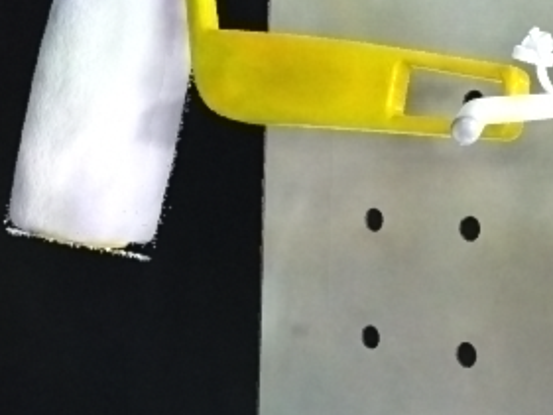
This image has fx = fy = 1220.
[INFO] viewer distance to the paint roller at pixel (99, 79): 0.314 m.
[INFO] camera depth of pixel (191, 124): 0.451 m.
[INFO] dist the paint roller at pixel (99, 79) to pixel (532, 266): 0.121 m.
